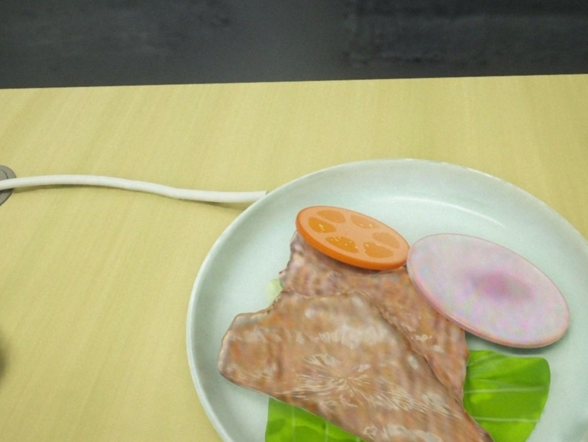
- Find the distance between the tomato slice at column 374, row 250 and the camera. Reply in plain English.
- That's 28.7 cm.
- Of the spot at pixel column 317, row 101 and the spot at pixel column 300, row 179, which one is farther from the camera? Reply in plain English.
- The spot at pixel column 317, row 101, I'd say.
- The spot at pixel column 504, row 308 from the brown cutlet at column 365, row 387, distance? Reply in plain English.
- I get 8.5 cm.
